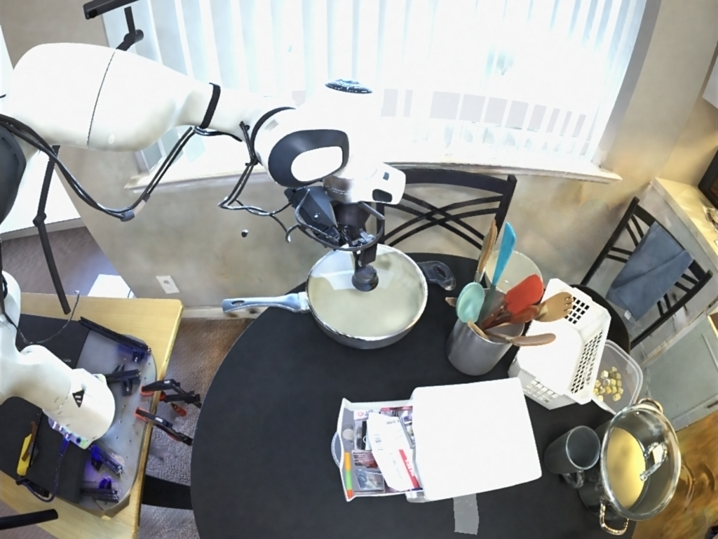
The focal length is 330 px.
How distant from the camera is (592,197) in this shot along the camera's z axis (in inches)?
46.64

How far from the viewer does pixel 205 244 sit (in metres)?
1.239

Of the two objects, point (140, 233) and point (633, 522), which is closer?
point (633, 522)

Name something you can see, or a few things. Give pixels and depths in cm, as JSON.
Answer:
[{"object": "glass lid", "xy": [376, 314], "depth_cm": 68.5}, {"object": "white plastic basket", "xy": [540, 366], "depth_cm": 68.9}, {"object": "frying pan", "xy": [295, 304], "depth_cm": 72.2}, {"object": "blue cloth", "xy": [655, 278], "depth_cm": 97.7}]

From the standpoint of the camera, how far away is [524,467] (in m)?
0.407

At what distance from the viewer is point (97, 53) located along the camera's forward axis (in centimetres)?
19.8

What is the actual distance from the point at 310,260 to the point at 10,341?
111.3cm

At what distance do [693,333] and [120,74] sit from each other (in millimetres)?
1866

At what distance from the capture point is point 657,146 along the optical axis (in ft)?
3.154

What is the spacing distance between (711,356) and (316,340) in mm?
1574

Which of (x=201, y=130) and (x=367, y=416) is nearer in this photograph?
(x=201, y=130)

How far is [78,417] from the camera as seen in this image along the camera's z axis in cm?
45.9

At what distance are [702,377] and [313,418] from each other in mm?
1576

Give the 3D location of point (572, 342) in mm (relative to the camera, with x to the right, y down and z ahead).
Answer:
(550, 189, 726)

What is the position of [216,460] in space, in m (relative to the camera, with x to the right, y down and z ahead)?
(-0.283, 0.378, 0.547)

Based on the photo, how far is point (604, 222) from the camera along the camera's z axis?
1.305 metres

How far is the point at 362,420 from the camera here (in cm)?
50.7

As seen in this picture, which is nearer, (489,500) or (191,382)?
(489,500)
